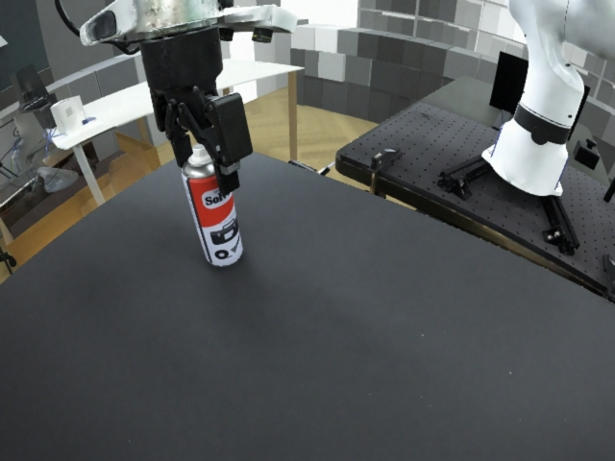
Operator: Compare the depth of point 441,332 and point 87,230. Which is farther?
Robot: point 87,230
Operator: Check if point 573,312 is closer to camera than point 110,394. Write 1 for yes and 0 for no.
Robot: 0
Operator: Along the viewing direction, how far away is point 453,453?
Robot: 225 millimetres
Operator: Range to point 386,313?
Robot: 352 millimetres
